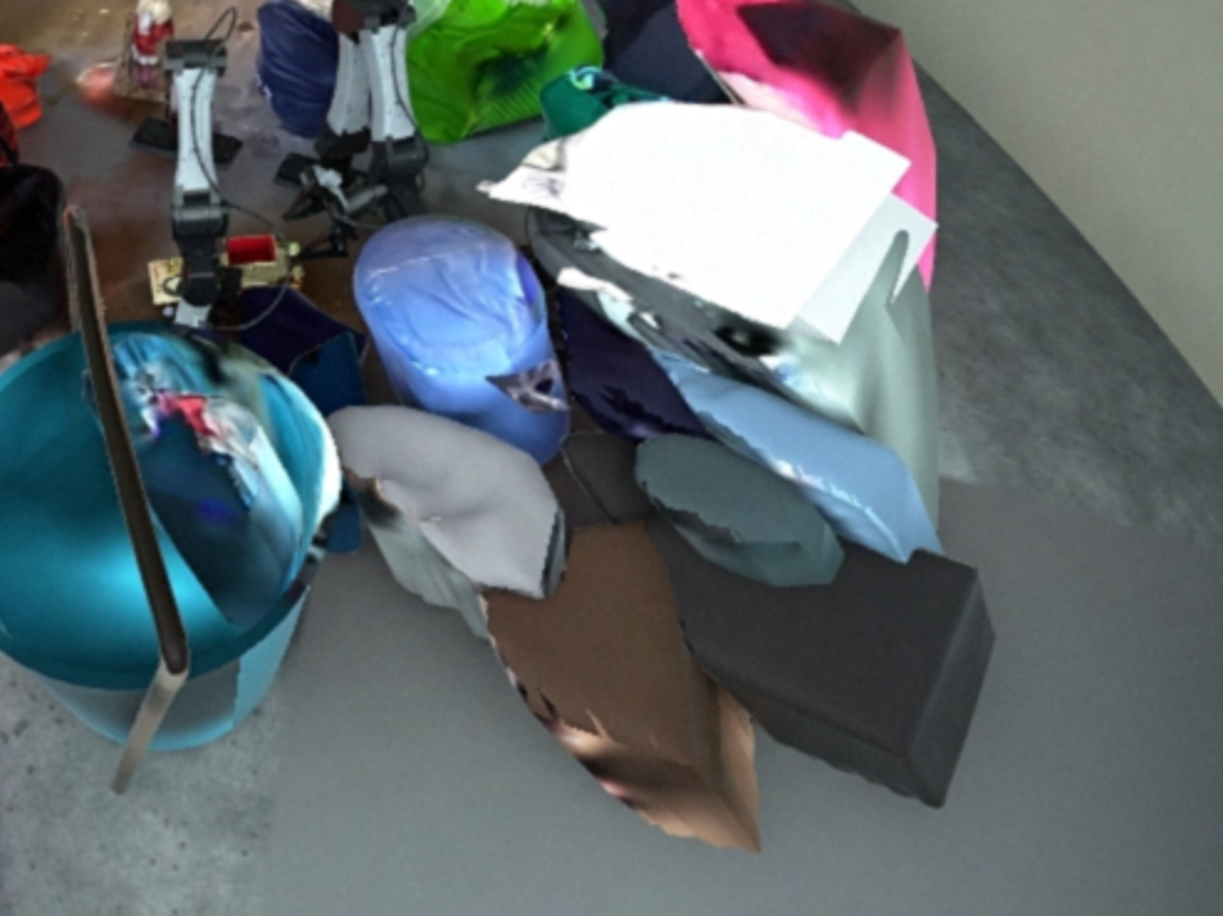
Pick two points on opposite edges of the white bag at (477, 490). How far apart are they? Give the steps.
True span ≈ 23.6 cm
Endpoints: (379, 542), (534, 460)
Apparent span = √((534 - 379)² + (542 - 460)²) = 175 px
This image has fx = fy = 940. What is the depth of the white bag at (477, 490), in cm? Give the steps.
Depth = focal length · true span / apparent span = 940 · 23.6 / 175 = 126.8 cm
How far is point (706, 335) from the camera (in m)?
1.281
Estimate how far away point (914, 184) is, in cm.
197.6
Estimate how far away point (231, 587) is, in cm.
93.3
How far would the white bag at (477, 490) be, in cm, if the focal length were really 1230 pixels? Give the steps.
Depth = focal length · true span / apparent span = 1230 · 23.6 / 175 = 165.9 cm
